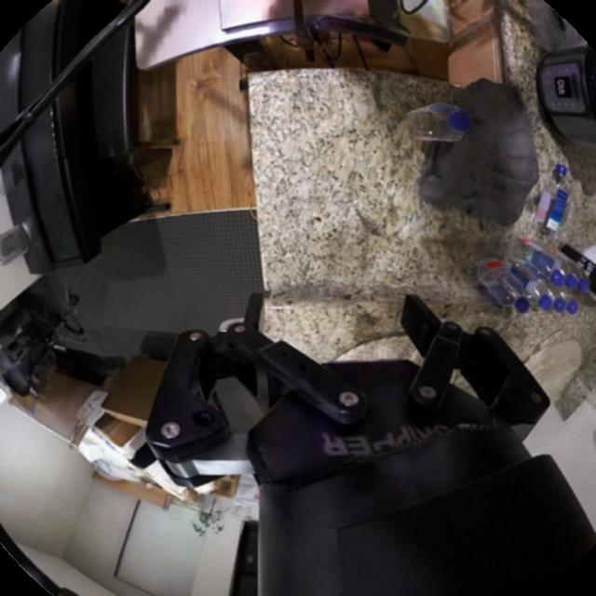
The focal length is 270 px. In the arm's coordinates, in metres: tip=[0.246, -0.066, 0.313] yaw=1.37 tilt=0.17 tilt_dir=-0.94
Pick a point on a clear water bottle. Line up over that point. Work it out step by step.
Clear water bottle: pixel (421, 123)
Spot straight below the gripper: (326, 190)
Gap right in the image ≈ 0.148 m
Gap up in the image ≈ 0.155 m
Image right, in the arm's axes = (cos(yaw), sin(yaw)) = (cos(1.37), sin(1.37)) = (0.199, 0.980)
Image up, in the arm's axes = (-sin(yaw), cos(yaw)) = (-0.980, 0.199)
Move = gap right × image right + gap up × image up = 0.148 × (0.199, 0.980) + 0.155 × (-0.980, 0.199) = (-0.122, 0.176) m
New position = tip + move = (0.246, -0.066) + (-0.122, 0.176) = (0.124, 0.110) m
Length of the move = √((-0.122)² + 0.176²) = 0.214 m
Lined up before moving (within 0.02 m)? 0.214 ≥ 0.02, so no
